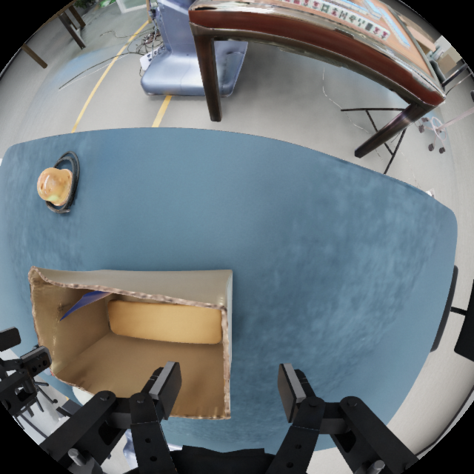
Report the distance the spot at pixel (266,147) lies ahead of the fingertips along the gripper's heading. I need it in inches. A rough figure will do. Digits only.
7
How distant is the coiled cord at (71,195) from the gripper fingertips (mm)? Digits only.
385
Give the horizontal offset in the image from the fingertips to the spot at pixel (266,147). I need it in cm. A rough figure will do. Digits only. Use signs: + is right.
5
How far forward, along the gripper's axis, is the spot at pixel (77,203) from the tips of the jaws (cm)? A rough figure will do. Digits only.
18
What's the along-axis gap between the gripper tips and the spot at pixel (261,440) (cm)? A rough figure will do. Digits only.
19
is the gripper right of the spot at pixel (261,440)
No.
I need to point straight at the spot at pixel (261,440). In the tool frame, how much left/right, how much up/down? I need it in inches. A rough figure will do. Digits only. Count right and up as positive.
[2, -15]
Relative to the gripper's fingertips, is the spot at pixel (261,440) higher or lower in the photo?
Lower.
